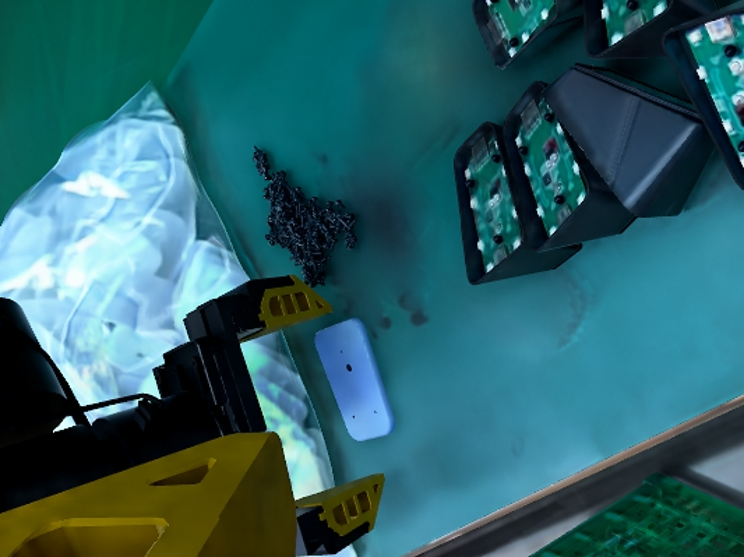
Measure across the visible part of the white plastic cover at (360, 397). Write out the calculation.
Physical size ≈ 7.1 cm
Opposite edges: (336, 323), (374, 438)
Size in pixels = √((374 − 336)² + (438 − 323)²) = 121 px
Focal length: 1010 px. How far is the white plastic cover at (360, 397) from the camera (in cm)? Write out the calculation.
Depth = focal length × physical size ÷ size in pixels = 1010 × 7.1 ÷ 121 = 59.3 cm
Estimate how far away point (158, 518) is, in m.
0.08
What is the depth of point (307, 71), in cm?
56.6
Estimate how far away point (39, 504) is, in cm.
8.6
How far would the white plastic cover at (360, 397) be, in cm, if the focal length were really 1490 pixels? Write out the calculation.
Depth = focal length × physical size ÷ size in pixels = 1490 × 7.1 ÷ 121 = 87.4 cm
